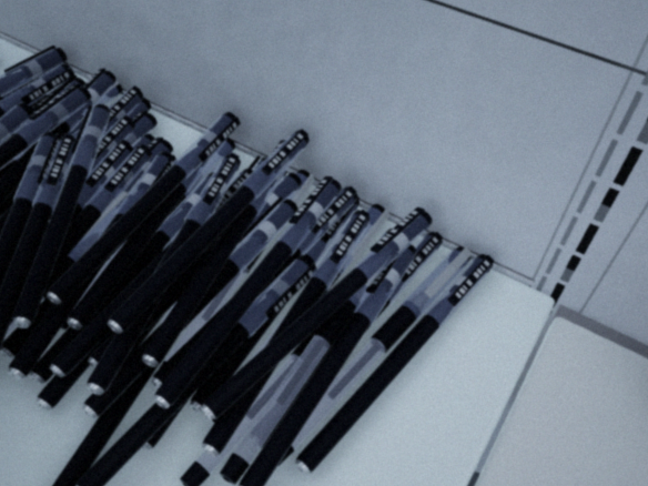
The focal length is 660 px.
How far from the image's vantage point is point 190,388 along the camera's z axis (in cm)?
29.4

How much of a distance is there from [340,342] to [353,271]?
36mm

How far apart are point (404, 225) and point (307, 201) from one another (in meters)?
0.053

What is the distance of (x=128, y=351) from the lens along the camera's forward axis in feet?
0.972

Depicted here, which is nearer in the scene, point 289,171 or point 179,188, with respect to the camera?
point 179,188

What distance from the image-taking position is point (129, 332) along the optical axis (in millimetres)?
298

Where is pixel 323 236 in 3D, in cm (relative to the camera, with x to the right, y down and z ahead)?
(0.0, -0.3, 35.5)

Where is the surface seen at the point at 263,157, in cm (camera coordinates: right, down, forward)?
(-3.7, -5.3, 40.7)

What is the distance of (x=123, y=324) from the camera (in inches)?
11.48

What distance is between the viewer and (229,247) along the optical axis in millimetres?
330

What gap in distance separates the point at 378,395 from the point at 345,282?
2.17 inches

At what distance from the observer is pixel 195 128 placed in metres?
0.424

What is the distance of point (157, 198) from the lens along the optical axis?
0.350 m

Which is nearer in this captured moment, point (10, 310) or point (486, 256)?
point (10, 310)

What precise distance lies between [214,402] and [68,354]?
0.253ft

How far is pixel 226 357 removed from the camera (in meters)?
0.307

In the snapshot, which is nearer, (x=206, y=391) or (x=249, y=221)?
(x=206, y=391)
